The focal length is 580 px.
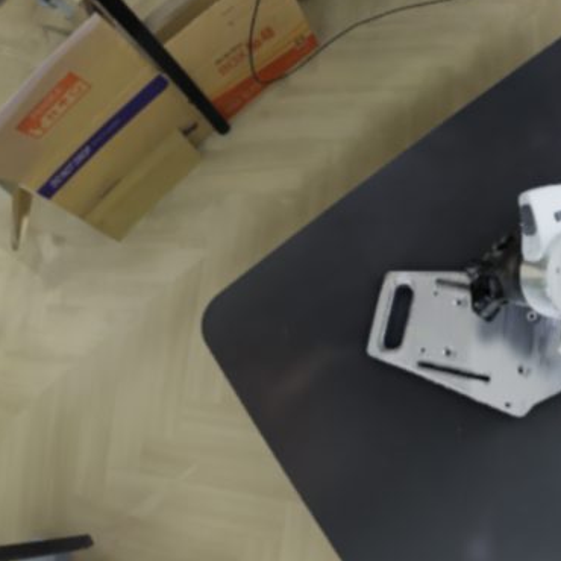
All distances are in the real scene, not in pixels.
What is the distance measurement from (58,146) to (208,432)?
0.916 meters

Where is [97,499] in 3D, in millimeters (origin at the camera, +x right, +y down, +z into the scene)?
(-575, 678, 1652)

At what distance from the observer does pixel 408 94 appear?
5.505 feet

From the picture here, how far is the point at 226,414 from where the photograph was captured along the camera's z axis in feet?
5.218

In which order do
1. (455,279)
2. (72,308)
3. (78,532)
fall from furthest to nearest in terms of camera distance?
(72,308) → (78,532) → (455,279)

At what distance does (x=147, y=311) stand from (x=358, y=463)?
3.838 ft

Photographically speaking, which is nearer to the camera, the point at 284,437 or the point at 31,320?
the point at 284,437

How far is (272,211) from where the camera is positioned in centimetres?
171.7

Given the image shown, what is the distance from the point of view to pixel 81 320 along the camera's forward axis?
72.71 inches

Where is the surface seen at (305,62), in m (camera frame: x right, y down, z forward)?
(0.082, -0.725, 1.831)

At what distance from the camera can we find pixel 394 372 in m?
0.746

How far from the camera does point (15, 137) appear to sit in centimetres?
139.3

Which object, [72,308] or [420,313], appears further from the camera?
[72,308]

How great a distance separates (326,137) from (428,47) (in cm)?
44.9

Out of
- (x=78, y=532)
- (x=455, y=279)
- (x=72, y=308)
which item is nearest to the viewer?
(x=455, y=279)

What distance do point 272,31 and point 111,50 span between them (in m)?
0.520

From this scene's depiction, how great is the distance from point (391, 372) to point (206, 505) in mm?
1005

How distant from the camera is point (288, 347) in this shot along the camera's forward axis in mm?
806

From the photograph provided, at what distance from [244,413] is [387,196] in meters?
0.934

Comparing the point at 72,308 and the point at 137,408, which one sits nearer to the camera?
the point at 137,408

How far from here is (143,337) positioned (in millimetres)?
1748

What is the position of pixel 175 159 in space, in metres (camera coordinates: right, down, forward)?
(-0.330, -0.380, 1.771)

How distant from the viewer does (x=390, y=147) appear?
5.410 ft
